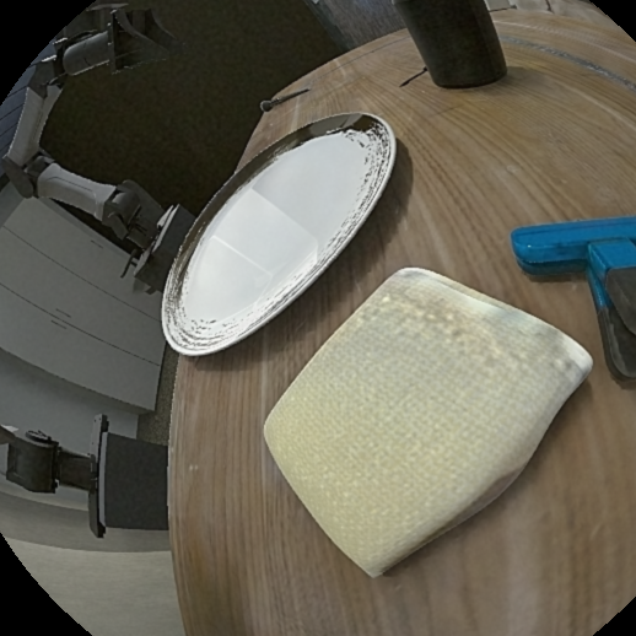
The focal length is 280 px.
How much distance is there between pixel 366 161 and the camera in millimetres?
173

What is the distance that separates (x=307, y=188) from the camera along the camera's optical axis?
0.682 feet

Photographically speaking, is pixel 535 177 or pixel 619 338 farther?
pixel 535 177

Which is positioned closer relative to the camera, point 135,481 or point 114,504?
point 114,504

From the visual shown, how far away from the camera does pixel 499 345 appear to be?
0.066 m

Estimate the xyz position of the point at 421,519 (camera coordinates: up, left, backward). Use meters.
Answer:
(-0.056, -0.027, -0.059)

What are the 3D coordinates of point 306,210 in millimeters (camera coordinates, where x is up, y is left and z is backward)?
(78, 9, -192)

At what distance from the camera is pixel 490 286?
9.7 cm

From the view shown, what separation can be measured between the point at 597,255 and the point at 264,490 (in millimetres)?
170

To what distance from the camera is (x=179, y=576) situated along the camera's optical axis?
0.121 meters

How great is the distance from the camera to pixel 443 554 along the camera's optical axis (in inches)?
2.52

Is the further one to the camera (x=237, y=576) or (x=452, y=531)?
(x=237, y=576)

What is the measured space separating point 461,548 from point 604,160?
0.199m

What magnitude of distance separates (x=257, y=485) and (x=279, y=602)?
0.065m

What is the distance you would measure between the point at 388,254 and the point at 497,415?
0.317 feet

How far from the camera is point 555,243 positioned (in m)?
0.071

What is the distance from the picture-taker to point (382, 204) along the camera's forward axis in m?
0.154
